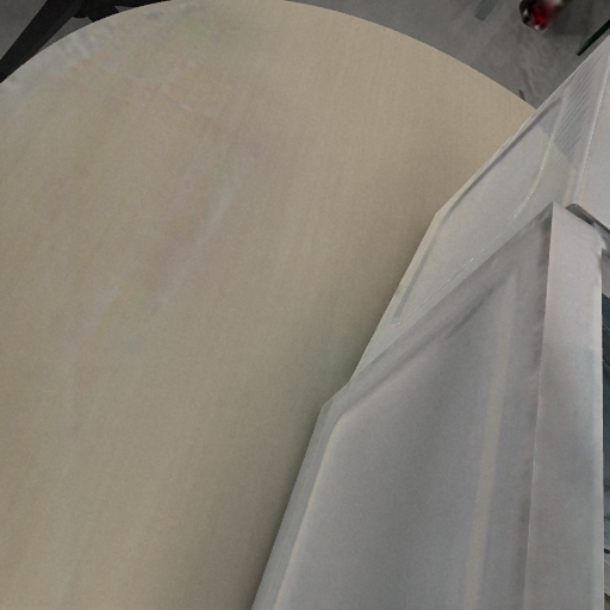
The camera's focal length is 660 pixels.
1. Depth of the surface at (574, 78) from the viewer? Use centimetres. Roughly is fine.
53 cm
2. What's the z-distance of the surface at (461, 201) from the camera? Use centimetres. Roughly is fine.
62 cm
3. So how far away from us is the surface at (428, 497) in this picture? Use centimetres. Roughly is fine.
27 cm
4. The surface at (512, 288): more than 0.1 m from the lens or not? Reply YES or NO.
YES
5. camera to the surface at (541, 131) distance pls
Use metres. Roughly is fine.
0.51 m
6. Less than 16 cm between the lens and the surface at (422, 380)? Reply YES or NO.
NO
